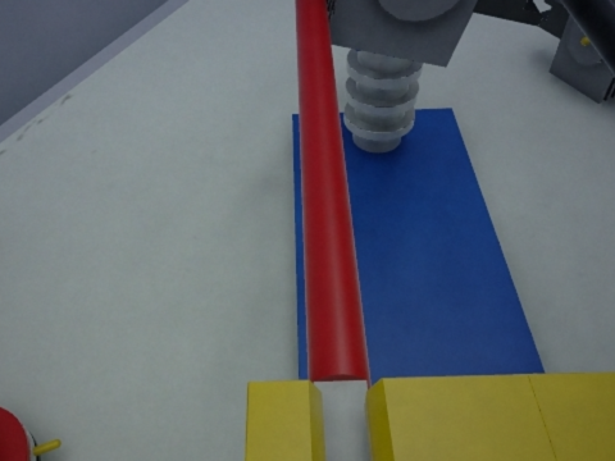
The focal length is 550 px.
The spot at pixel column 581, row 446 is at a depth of eighty-three millimetres.
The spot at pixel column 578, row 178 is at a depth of three hundred eighty-one millimetres.
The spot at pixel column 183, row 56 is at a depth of four hundred ninety-five millimetres.
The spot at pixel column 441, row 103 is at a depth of four hundred forty-one millimetres.
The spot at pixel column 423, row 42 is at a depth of two hundred twenty-one millimetres.
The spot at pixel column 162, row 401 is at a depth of two hundred seventy-five millimetres.
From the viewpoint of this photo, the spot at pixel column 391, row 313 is two hundred ninety-eight millimetres away.
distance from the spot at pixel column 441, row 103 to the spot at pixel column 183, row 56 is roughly two hundred thirty-one millimetres
